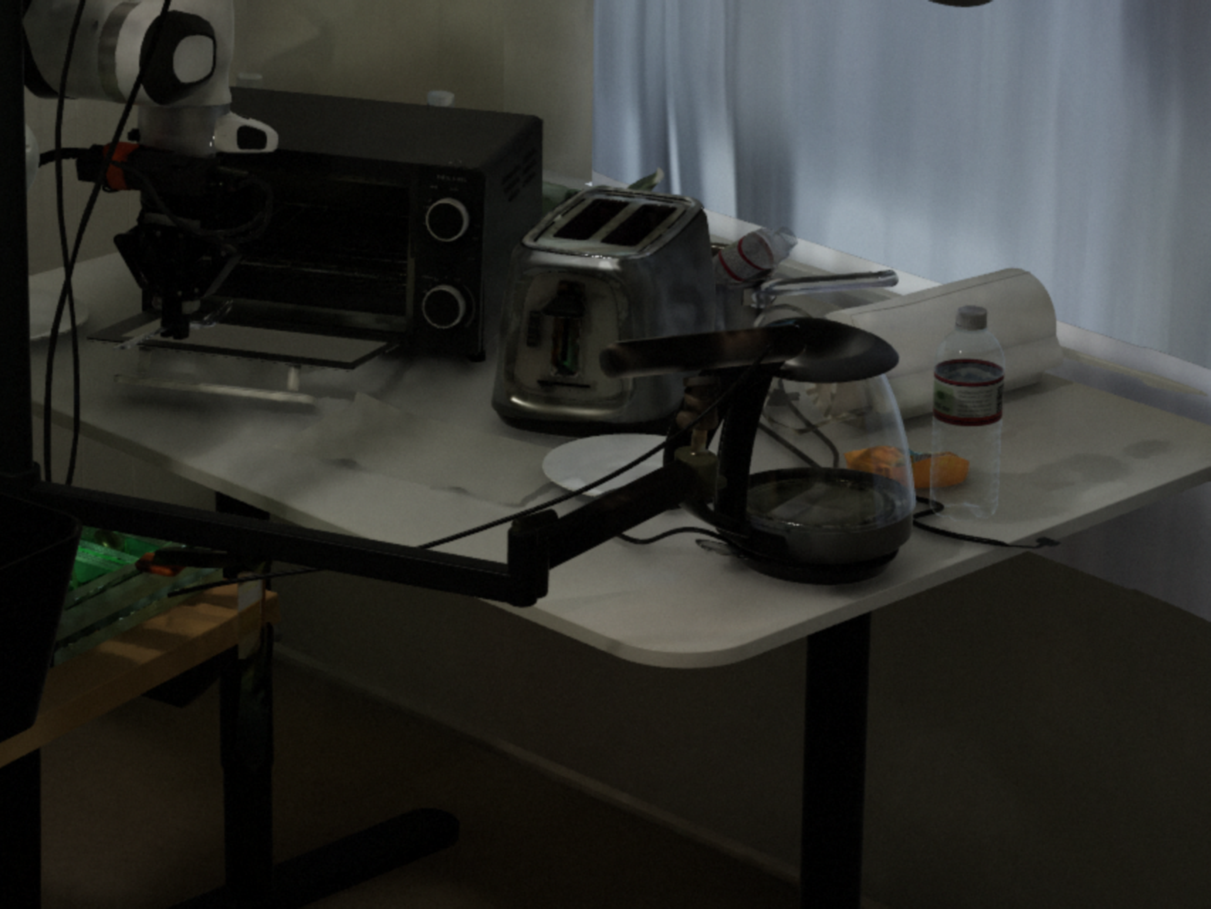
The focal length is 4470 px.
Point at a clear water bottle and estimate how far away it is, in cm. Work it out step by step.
Location: (960, 445)
Endpoints: (961, 521), (971, 331)
Apparent size = sqrt((971 - 961)^2 + (521 - 331)^2) = 190 px
Real size: about 17.7 cm
Distance = focal length * real size / apparent size = 4470 * 17.7 / 190 = 416.4 cm
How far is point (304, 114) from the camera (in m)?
4.581
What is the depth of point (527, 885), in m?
5.056
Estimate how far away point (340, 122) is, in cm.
455.3
